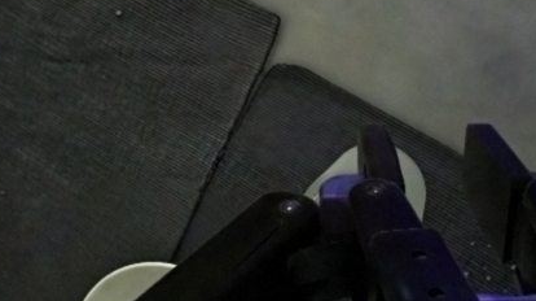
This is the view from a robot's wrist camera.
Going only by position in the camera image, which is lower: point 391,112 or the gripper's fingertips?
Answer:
The gripper's fingertips
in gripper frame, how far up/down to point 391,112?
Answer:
Down: 9.3 cm
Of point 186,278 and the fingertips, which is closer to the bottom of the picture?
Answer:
Point 186,278
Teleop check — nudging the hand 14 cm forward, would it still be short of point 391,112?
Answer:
Yes
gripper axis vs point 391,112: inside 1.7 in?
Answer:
No
